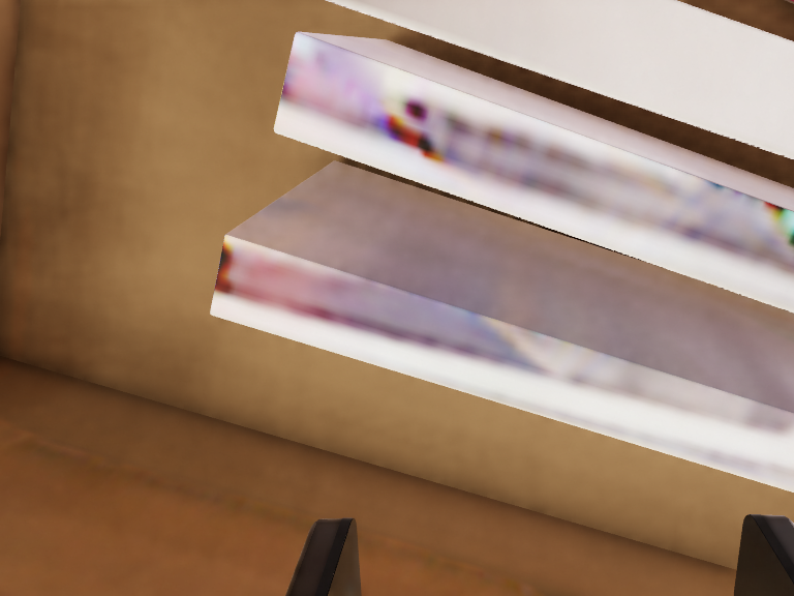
How far should the hand move laterally to line up with pixel (428,557)? (in inches) Use signs: + is left.
+1.3
which direction should the robot hand go, and how much, to face pixel (37,213) straight on
(in inches) Positive means left and up.
[+7.1, +1.4]
would 2in of forward travel leave the gripper short of pixel (428,557)
yes
Which way must you shift to be aligned with pixel (226,86): left or right?
left
How far vertically does pixel (428,557) sit from the gripper's forward line, in the gripper's own frame? (in inches) Positive means up.
-3.3
How far ahead of the fingertips is pixel (37,213), measured along the gripper's pointing direction? (in inches)
5.5
How far ahead of the fingertips is pixel (226,86), measured along the gripper's pointing direction? (in inches)
5.4
